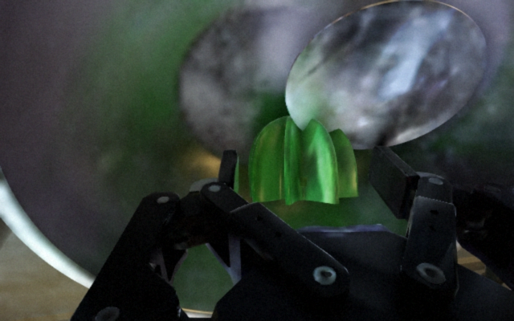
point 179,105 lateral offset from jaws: 6.7 cm to the left.
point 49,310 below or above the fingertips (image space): Below.
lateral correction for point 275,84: 1.5 cm to the left.
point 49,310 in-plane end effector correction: 21.3 cm to the left, 16.9 cm down.
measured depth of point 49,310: 26.9 cm.
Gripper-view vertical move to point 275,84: Up.
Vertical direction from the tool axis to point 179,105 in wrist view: Up.
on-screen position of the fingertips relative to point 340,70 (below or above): Below.
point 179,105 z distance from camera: 16.0 cm.
